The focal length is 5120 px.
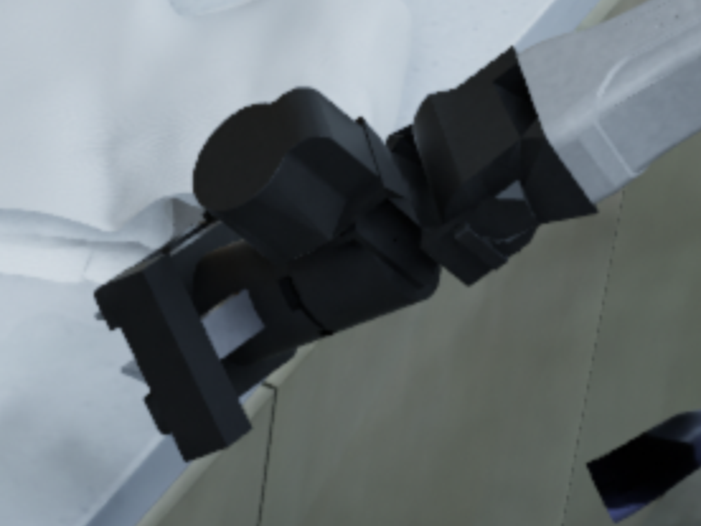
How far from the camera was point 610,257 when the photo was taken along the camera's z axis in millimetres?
3198

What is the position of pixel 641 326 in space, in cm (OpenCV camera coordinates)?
(18.9, 4.1, 333.1)

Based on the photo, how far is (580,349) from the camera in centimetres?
322.0

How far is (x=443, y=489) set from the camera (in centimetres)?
306.8

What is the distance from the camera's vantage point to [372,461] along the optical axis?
2916 mm

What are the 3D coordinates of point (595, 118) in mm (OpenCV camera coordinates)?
(110, -65, 2308)

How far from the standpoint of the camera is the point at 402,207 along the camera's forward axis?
2.329 meters

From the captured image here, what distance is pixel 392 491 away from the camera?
9.763 feet

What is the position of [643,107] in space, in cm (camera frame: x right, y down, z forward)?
(13.2, -7.0, 231.4)

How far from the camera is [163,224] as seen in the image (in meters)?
2.644

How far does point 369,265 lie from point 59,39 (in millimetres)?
446

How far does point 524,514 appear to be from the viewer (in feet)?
10.686

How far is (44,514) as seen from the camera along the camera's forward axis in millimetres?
2488

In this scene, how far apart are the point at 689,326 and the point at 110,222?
0.891 metres
